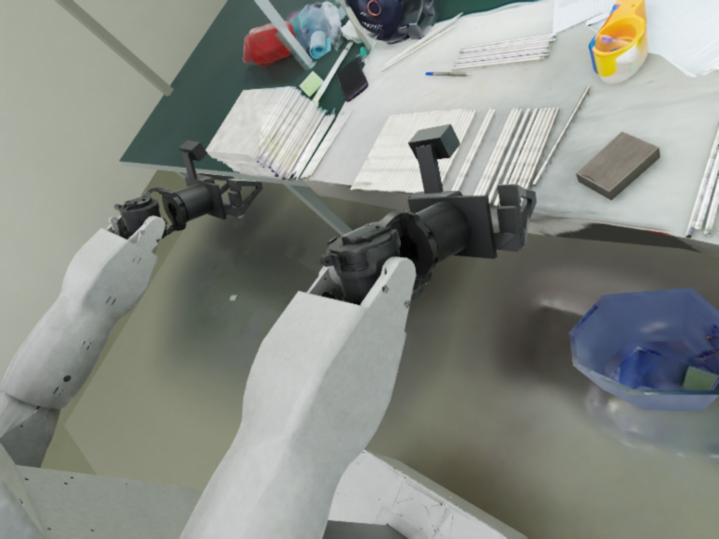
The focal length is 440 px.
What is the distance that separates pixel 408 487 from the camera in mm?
1144

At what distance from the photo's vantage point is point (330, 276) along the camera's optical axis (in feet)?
1.395

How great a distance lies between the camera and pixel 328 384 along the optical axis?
33.0 cm

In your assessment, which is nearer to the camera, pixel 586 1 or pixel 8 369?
pixel 8 369

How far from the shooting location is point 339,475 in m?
0.356

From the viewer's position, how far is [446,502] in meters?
1.077

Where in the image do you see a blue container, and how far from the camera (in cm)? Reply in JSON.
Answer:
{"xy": [651, 353], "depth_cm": 118.8}

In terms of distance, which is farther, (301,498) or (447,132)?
(447,132)

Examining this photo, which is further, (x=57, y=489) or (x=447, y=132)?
(x=57, y=489)

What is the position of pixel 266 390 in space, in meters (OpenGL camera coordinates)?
(-0.074, -0.096, -0.354)

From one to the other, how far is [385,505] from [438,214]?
979 mm

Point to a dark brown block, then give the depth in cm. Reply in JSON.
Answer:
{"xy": [614, 177], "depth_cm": 70.0}

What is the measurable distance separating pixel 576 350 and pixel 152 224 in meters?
0.955

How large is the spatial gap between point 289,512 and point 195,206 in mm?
603

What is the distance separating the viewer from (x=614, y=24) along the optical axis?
31.63 inches

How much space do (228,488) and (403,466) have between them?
1081 millimetres

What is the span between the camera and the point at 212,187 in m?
0.797

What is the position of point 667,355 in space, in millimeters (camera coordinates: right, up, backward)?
(809, -225, -1165)

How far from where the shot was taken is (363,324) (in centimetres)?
34.8
